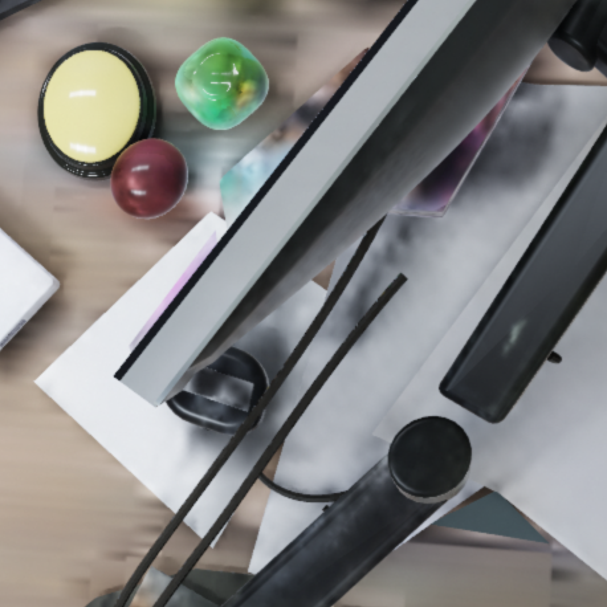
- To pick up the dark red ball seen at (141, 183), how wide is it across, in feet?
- Edge to edge, the dark red ball seen at (141, 183) spans 0.2 feet.
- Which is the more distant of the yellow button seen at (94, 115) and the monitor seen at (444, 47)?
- As for the yellow button seen at (94, 115) and the monitor seen at (444, 47), the farther away is the yellow button.
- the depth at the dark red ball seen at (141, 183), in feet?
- The dark red ball seen at (141, 183) has a depth from the camera of 4.6 feet.
